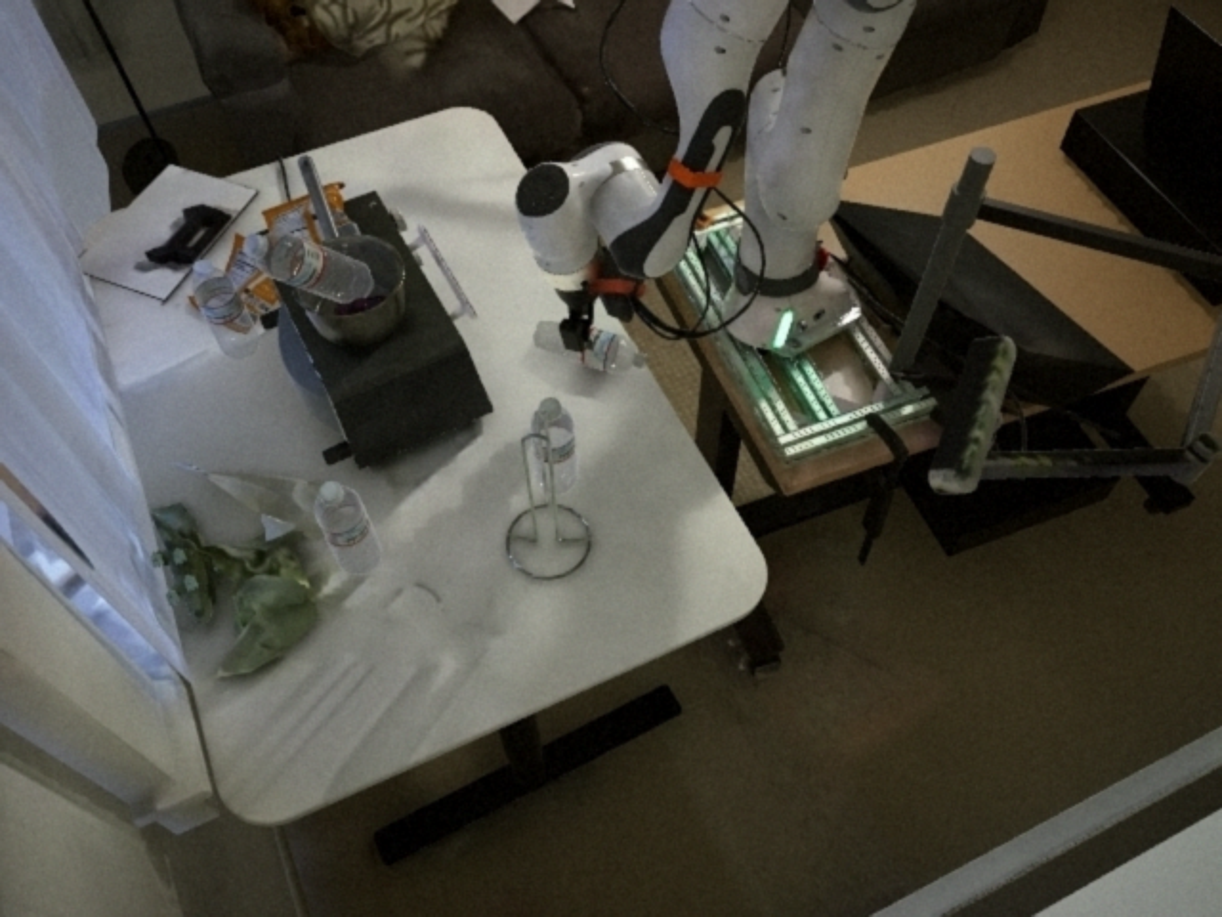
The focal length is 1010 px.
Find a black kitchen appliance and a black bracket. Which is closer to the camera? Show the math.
Black kitchen appliance: at (388, 394), depth ≈ 141.8 cm
Black bracket: at (180, 247), depth ≈ 176.7 cm
Compare the depths: 141.8 < 176.7
Answer: black kitchen appliance
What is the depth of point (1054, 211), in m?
1.821
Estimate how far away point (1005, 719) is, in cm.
206.7
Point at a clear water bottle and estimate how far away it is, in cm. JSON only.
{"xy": [224, 323], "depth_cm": 158.1}
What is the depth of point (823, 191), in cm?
126.2
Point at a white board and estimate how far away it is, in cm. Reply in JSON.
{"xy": [151, 207], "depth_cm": 185.2}
